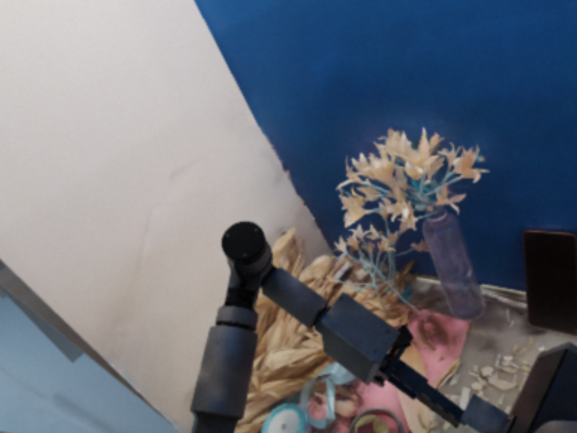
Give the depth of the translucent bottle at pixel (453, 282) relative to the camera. About 0.723 meters.
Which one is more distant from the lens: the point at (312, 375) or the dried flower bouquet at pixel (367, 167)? The point at (312, 375).
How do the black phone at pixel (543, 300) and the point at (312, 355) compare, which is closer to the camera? The black phone at pixel (543, 300).
